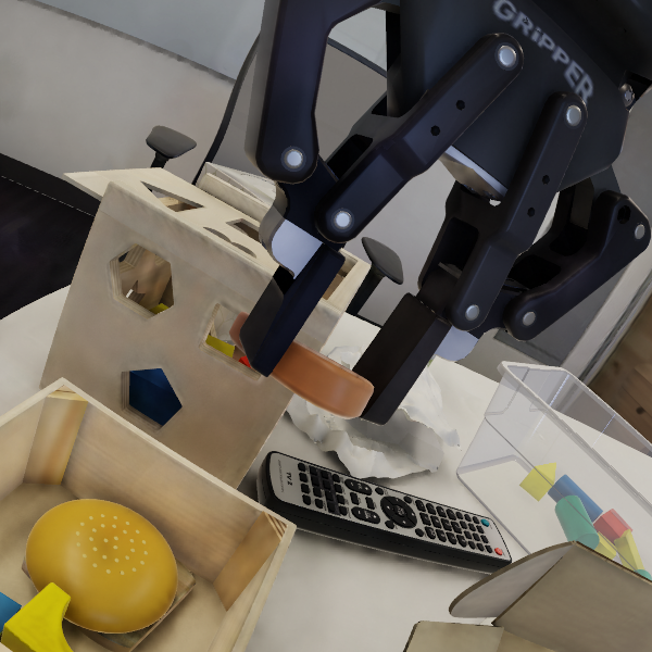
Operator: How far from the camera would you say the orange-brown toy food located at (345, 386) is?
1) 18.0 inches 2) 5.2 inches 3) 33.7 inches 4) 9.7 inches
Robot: 2)
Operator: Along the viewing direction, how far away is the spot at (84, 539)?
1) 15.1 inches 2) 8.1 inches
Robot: 2)
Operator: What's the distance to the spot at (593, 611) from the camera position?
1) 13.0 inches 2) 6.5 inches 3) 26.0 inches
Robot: 2)
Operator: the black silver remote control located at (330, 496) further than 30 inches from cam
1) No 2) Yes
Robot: 1)
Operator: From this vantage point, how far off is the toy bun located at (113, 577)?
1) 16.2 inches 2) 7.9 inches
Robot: 2)
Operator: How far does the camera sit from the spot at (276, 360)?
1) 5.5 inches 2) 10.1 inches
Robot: 1)
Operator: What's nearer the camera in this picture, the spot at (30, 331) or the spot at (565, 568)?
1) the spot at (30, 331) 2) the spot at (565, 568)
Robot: 2)
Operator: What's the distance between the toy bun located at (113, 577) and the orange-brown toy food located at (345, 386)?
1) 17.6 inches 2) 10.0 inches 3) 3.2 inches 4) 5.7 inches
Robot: 4)
